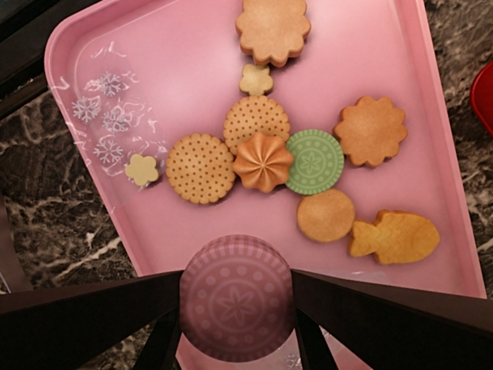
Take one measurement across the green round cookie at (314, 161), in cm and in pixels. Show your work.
Physical size ≈ 4.0 cm
Edges: (313, 194), (315, 129)
Apparent size = √((315 - 313)² + (194 - 129)²) = 65 px
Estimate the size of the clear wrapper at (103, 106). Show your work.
Physical size ≈ 8.5 cm
Edges: (82, 63), (144, 187)
Apparent size = √((144 - 82)² + (187 - 63)²) = 139 px
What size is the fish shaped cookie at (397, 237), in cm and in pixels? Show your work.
Physical size ≈ 5.5 cm
Edges: (350, 234), (439, 240)
Apparent size = √((439 - 350)² + (240 - 234)²) = 89 px
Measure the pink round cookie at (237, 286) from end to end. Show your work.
Physical size ≈ 4.1 cm
Edges: (237, 234), (237, 362)
Apparent size = 362 - 234 = 128 px
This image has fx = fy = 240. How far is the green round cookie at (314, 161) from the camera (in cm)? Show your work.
Distance from the camera = focal length × physical size / apparent size = 240 × 4.0 / 65 = 14.8 cm
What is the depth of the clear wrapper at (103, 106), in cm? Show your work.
Distance from the camera = focal length × physical size / apparent size = 240 × 8.5 / 139 = 14.7 cm
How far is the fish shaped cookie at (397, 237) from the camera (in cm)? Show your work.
Distance from the camera = focal length × physical size / apparent size = 240 × 5.5 / 89 = 14.8 cm
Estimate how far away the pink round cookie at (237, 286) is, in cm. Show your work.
Distance from the camera = focal length × physical size / apparent size = 240 × 4.1 / 128 = 7.7 cm
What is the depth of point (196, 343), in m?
0.077
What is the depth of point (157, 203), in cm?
16.9
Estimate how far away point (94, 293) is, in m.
0.036
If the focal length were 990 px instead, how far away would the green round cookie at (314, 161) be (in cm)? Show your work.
Distance from the camera = focal length × physical size / apparent size = 990 × 4.0 / 65 = 60.9 cm
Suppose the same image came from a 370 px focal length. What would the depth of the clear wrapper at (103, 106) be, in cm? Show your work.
Distance from the camera = focal length × physical size / apparent size = 370 × 8.5 / 139 = 22.6 cm
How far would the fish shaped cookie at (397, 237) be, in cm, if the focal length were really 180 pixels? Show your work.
Distance from the camera = focal length × physical size / apparent size = 180 × 5.5 / 89 = 11.1 cm
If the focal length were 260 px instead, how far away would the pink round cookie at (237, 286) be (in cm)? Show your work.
Distance from the camera = focal length × physical size / apparent size = 260 × 4.1 / 128 = 8.3 cm
